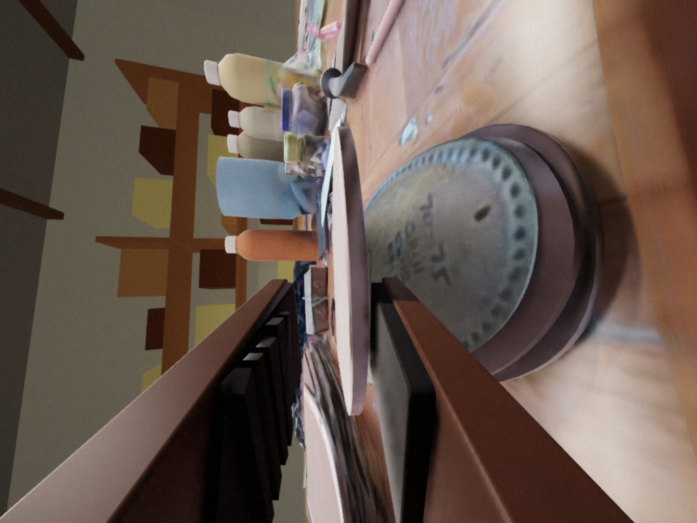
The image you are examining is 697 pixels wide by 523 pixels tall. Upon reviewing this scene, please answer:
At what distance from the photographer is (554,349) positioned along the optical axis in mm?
76

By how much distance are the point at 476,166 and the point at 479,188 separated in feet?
0.033

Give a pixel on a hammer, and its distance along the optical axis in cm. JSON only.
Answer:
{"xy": [333, 83], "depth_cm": 30.6}

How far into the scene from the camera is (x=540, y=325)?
0.076 meters

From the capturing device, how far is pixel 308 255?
1.821 feet

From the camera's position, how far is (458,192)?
0.353ft

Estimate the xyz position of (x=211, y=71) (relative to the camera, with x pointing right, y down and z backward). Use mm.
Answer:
(-287, -397, -480)

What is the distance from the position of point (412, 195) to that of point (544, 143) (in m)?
0.072

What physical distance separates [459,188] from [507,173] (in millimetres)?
24

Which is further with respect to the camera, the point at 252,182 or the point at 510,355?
the point at 252,182

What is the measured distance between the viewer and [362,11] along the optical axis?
243mm

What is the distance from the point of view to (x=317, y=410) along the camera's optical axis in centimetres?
26.2

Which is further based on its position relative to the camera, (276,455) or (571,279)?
(571,279)

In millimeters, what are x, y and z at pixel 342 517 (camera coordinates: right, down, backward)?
(-4, 174, -156)

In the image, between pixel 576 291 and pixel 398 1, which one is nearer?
pixel 576 291

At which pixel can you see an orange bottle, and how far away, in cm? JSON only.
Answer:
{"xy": [263, 240], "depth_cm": 51.8}

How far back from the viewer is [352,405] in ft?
0.224

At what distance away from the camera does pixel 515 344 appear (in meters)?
0.084

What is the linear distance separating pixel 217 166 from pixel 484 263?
1.755 feet
